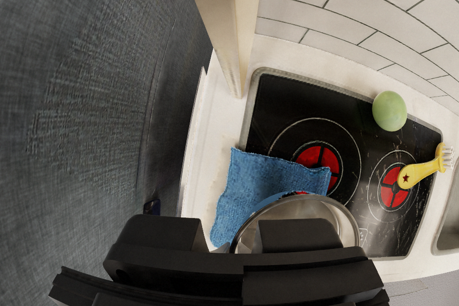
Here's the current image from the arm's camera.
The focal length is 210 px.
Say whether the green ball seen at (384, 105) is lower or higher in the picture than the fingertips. Higher.
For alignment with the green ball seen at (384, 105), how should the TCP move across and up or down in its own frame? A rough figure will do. Right 14 cm, up 10 cm.
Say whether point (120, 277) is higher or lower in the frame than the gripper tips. Lower.
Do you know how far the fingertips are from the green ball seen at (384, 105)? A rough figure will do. 19 cm.
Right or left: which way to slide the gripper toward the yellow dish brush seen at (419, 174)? Right!
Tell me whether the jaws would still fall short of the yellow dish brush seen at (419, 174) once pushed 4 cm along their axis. yes
